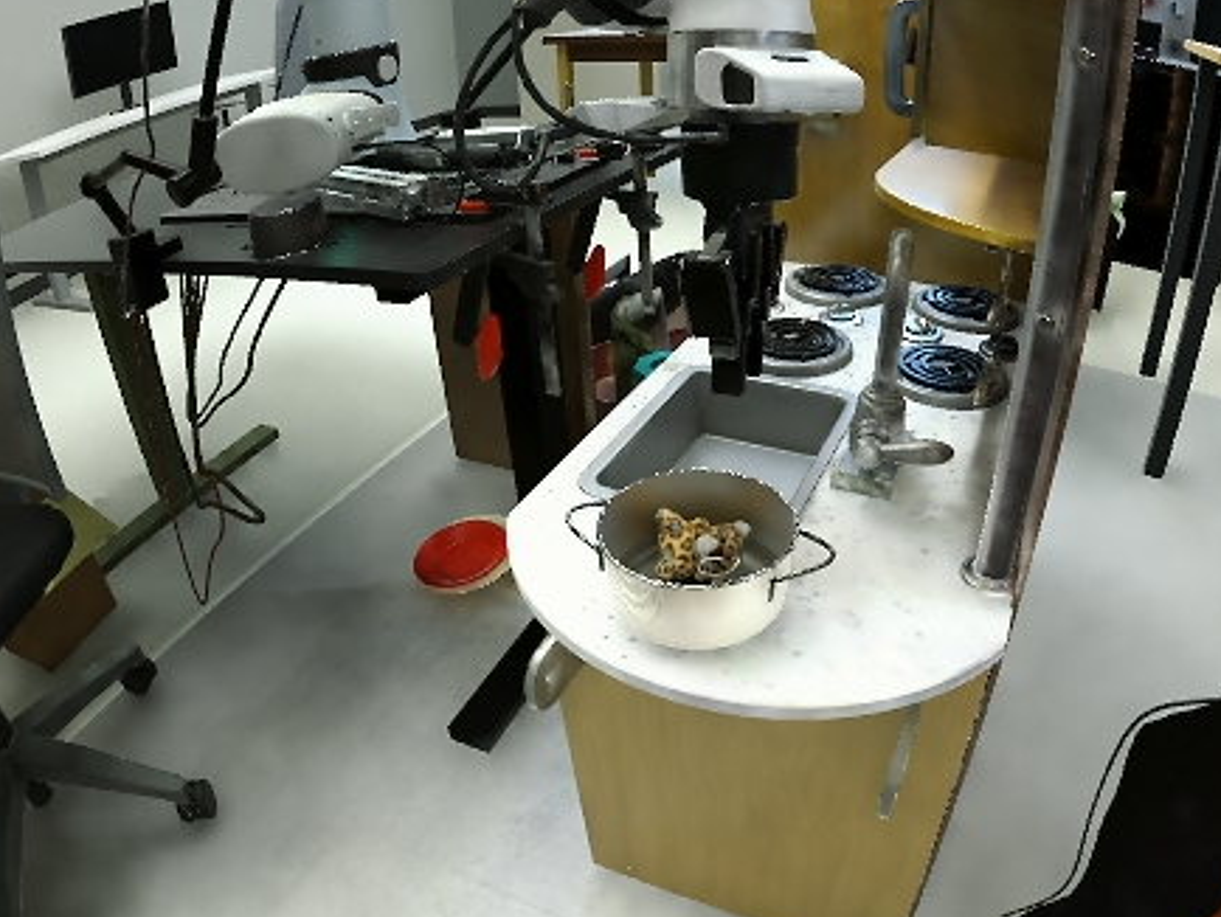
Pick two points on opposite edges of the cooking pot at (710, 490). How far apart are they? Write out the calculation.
True size ≈ 13.3 cm
Edge pixels: (613, 599), (787, 500)
Size in the image = √((787 - 613)² + (599 - 500)²) = 200 px
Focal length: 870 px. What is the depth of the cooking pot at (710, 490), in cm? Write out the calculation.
Depth = focal length · true size / size in the image = 870 · 13.3 / 200 = 57.9 cm
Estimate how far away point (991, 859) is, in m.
1.037
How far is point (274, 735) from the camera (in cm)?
119.0
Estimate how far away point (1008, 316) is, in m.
0.990
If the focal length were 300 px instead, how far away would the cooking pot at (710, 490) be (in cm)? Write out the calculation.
Depth = focal length · true size / size in the image = 300 · 13.3 / 200 = 19.9 cm
